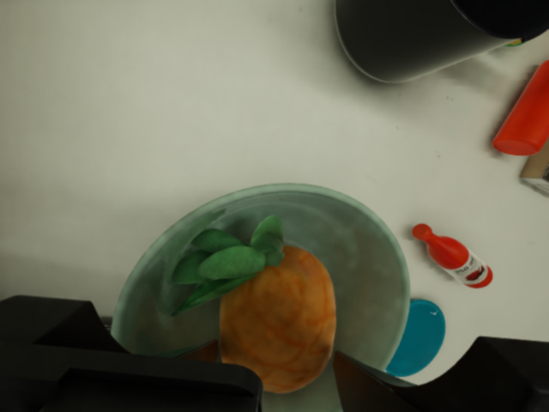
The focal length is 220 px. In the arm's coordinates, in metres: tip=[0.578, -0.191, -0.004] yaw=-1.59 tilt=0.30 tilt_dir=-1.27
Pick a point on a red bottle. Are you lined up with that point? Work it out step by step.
Red bottle: at (477, 275)
Going straight down, the gripper lands at: (259, 292)
Offset right in the picture ~ 0.228 m
Offset up in the picture ~ 0.011 m
Picture right, in the arm's axes = (cos(yaw), sin(yaw)) = (cos(-1.59), sin(-1.59)) = (-0.019, -1.000)
Picture up, in the arm's axes = (-sin(yaw), cos(yaw)) = (1.000, -0.019)
Move = offset right * picture right + offset up * picture up = 0.228 * (-0.019, -1.000) + 0.011 * (1.000, -0.019) = (0.007, -0.228) m
Target = tip + move = (0.578, -0.191) + (0.007, -0.228) = (0.585, -0.419) m
Length of the move = sqrt(0.007**2 + (-0.228)**2) = 0.228 m
Lined up (within 0.02 m)? 0.228 >= 0.02, so no
